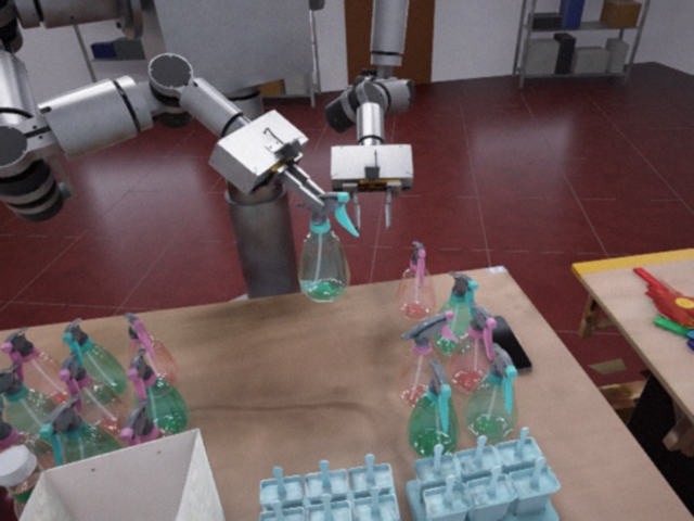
distance from camera to pixel (555, 308):
215.5 cm
pixel (244, 499) z-depth:
74.4 cm
more distant of pixel (328, 303) / pixel (351, 386):
pixel (328, 303)
pixel (351, 386) to pixel (544, 410) straight line:
35.0 cm
pixel (544, 410) depth:
84.7 cm
estimated depth of pixel (4, 154):
63.9 cm
depth to pixel (638, 465):
75.6 cm
